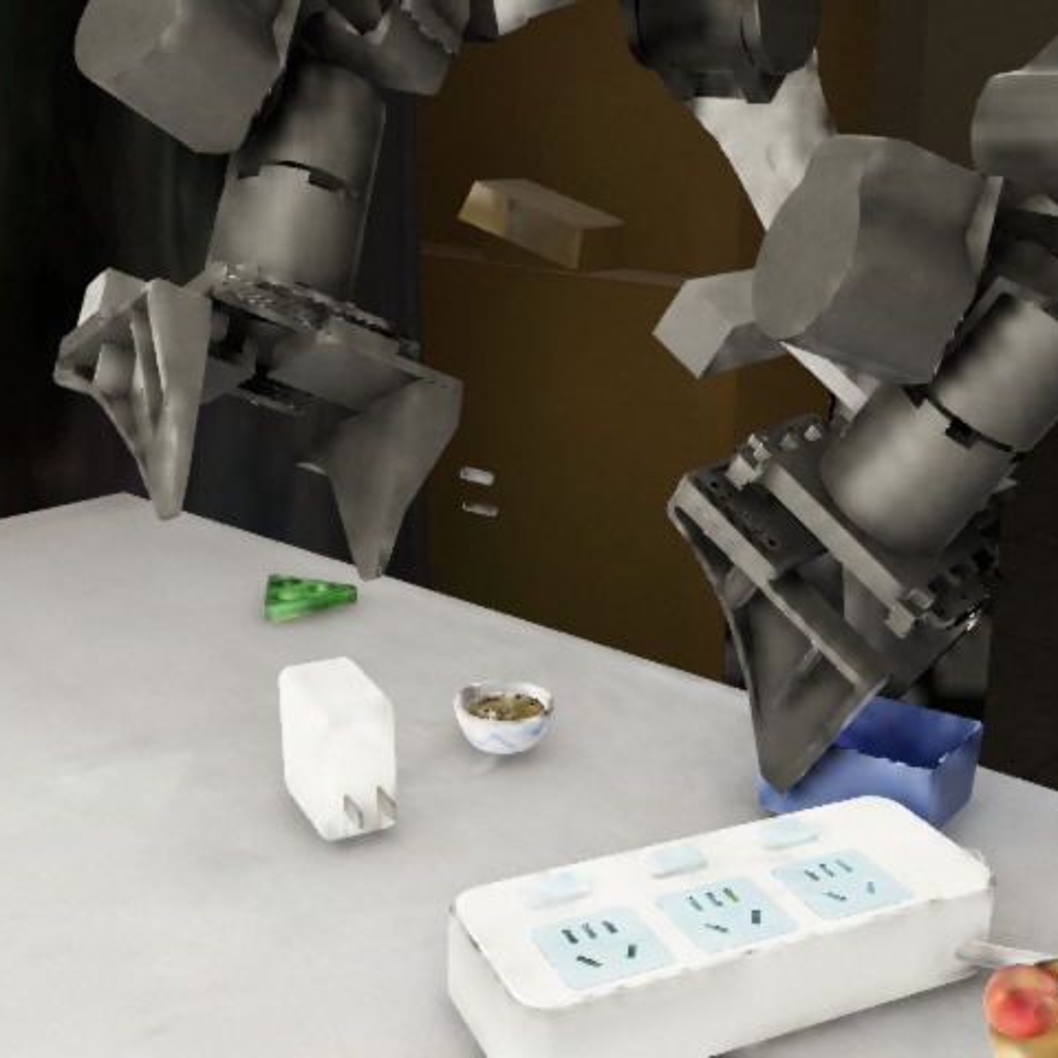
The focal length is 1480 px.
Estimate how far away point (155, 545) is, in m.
0.891
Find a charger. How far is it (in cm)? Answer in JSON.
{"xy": [340, 761], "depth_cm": 53.9}
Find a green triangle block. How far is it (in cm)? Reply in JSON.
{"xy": [300, 594], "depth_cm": 78.7}
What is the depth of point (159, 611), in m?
0.783
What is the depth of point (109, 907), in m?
0.507
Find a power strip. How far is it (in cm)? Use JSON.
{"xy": [781, 964], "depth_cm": 43.6}
